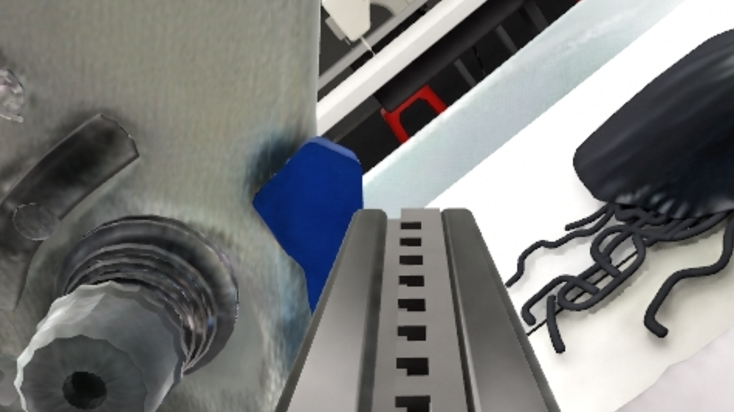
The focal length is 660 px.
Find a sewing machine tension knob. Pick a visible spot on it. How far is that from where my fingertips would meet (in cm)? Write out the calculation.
Where the fingertips would meet: pixel (414, 311), depth ≈ 7.2 cm
Sewing machine tension knob: pixel (110, 366), depth ≈ 7.5 cm
Forward = object depth − fingertip depth = 7.5 − 7.2 = 0.3 cm
Right of the fingertips ≈ -3.5 cm
Down from the fingertips ≈ 0.7 cm
Straight-line distance = √(forward² + right² + down²) = √(0.3² + (-3.5)² + 0.7²) = 3.6 cm
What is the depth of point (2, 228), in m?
0.098
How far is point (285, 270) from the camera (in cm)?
11.0
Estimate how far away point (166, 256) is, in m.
0.093
